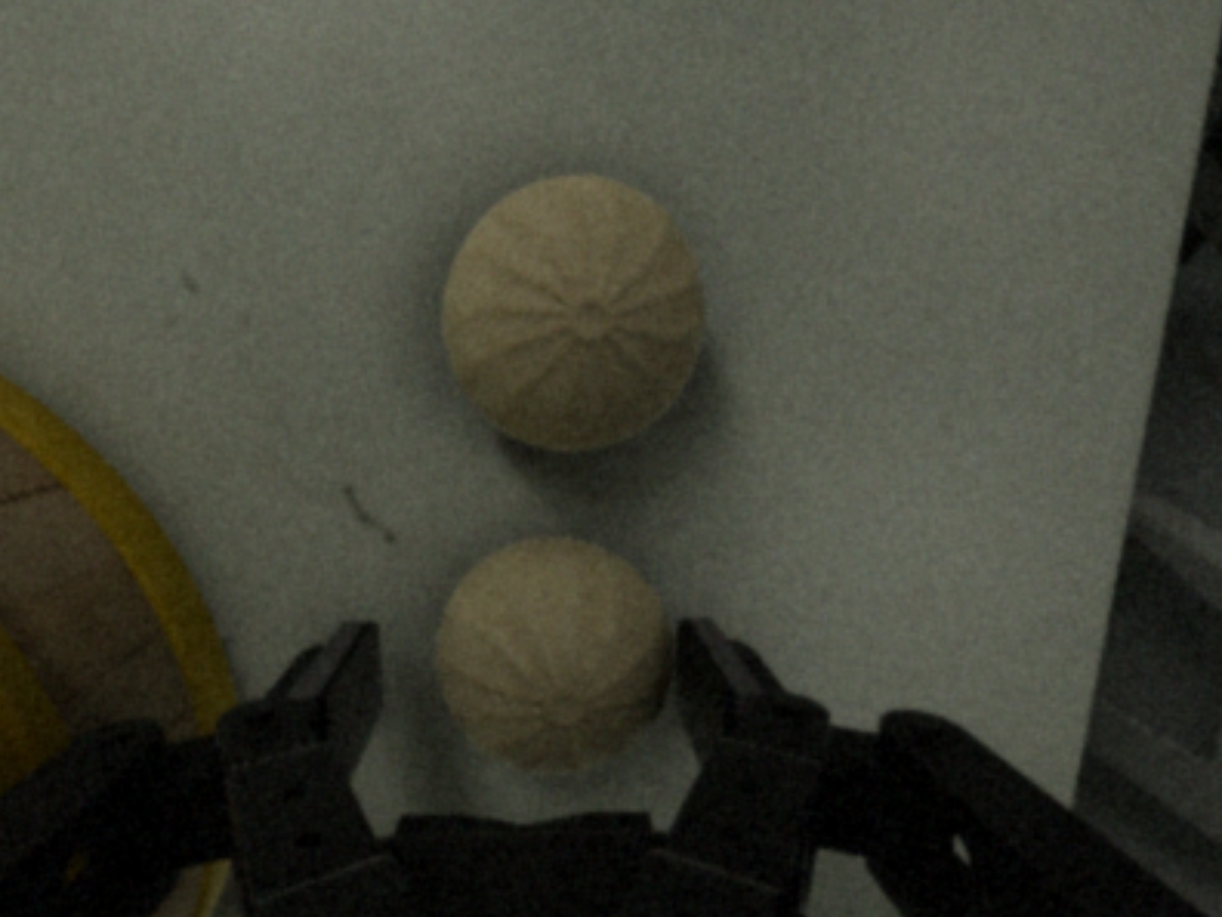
Query: What would you say the width of the white bun located at (597, 634) is?
Result: 0.049 meters.
Query: distance from camera to the white bun located at (597, 634)?
Result: 0.130 meters.
